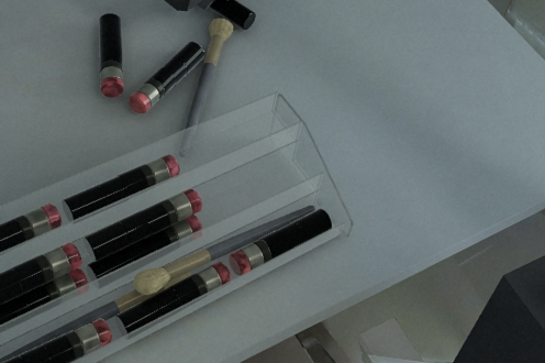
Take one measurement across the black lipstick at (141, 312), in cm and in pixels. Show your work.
True size ≈ 4.3 cm
Edge pixels: (117, 326), (176, 295)
Size in pixels = √((176 - 117)² + (326 - 295)²) = 67 px
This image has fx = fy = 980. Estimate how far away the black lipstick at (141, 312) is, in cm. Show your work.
Depth = focal length × true size / size in pixels = 980 × 4.3 / 67 = 62.9 cm
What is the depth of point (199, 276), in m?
0.673
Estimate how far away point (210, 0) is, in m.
0.835
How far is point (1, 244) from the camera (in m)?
0.621
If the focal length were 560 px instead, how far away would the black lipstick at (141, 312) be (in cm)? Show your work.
Depth = focal length × true size / size in pixels = 560 × 4.3 / 67 = 35.9 cm
